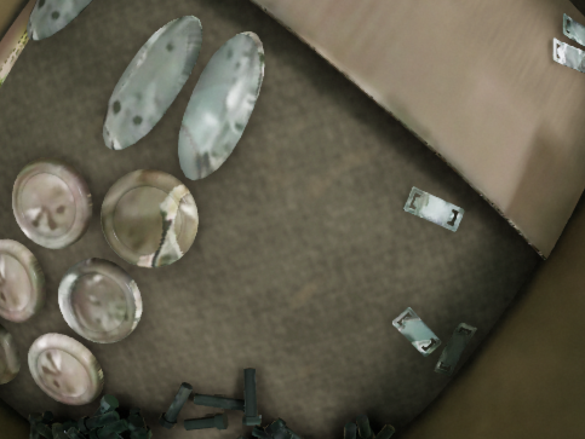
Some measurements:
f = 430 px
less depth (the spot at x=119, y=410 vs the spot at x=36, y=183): the spot at x=36, y=183
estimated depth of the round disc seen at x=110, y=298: 183 millimetres
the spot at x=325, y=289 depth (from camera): 193 millimetres
